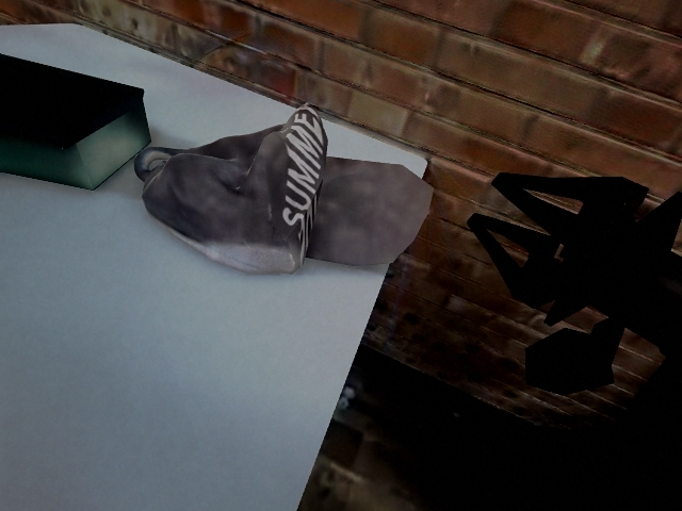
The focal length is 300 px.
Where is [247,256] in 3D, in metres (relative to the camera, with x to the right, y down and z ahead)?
(-0.080, 0.000, 0.257)

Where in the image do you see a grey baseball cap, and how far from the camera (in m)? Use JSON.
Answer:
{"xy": [262, 182], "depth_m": 0.213}

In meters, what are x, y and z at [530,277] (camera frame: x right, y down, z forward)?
(0.152, 0.018, 0.243)

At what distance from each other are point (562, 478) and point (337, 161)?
839 millimetres

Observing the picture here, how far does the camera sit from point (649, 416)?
0.52 m

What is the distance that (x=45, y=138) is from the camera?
26.7 centimetres

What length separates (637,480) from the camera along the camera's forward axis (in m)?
0.45

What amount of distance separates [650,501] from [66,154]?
843 millimetres

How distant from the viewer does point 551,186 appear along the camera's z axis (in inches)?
8.52

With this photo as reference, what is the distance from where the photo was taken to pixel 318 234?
11.63 inches

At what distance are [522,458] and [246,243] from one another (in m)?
0.79

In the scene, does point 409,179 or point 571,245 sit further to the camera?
point 409,179

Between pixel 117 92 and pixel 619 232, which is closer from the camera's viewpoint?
pixel 619 232

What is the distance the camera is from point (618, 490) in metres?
0.45

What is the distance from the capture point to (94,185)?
30.2 centimetres

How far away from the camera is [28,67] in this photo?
322 mm

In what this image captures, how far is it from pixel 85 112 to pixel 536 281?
43.0 cm

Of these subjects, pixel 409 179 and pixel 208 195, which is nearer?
pixel 208 195
